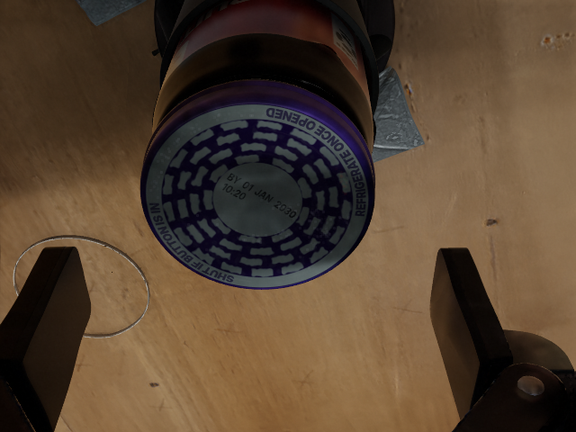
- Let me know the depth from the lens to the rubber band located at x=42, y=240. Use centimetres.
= 36.2
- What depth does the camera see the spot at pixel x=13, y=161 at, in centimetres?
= 33.4
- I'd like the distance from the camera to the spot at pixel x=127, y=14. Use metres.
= 0.288
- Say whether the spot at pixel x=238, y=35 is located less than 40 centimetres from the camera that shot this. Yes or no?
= Yes
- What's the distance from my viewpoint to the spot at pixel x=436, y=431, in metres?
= 0.461
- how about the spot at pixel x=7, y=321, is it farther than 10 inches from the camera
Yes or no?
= No
